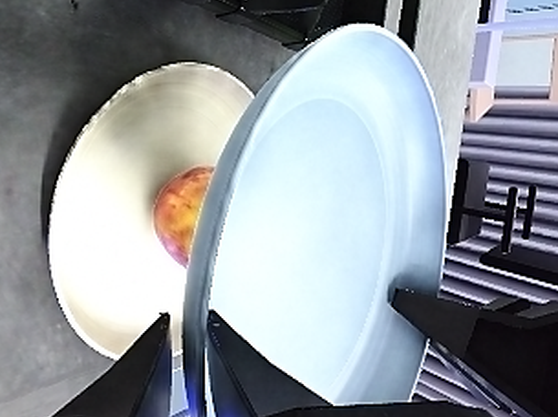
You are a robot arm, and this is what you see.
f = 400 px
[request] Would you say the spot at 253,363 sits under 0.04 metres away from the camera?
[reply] nope
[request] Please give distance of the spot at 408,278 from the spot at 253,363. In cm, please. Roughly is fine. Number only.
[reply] 18
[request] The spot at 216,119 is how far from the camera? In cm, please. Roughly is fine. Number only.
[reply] 29
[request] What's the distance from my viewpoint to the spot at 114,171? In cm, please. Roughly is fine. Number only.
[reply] 23
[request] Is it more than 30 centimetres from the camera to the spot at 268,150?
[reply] nope
